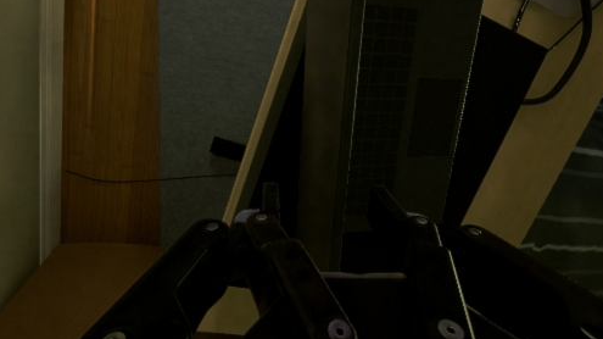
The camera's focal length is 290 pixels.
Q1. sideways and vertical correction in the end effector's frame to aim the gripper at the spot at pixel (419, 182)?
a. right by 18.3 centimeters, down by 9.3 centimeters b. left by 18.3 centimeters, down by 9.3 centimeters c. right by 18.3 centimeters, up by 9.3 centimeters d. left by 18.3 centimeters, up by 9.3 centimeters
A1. a

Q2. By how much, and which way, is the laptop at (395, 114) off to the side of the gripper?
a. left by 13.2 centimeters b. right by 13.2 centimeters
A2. b

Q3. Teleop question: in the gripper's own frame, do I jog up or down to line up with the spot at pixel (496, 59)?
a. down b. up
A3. b

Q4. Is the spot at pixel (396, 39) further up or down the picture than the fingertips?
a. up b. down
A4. a

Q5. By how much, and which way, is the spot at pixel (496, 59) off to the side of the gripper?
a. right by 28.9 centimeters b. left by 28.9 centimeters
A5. a

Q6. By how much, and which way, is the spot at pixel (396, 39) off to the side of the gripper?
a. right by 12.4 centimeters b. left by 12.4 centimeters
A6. a

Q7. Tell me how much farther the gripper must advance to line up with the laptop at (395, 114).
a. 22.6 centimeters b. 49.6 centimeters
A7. a

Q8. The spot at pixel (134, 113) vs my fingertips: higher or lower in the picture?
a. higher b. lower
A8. a

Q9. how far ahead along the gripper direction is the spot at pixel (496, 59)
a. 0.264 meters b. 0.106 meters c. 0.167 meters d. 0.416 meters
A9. a

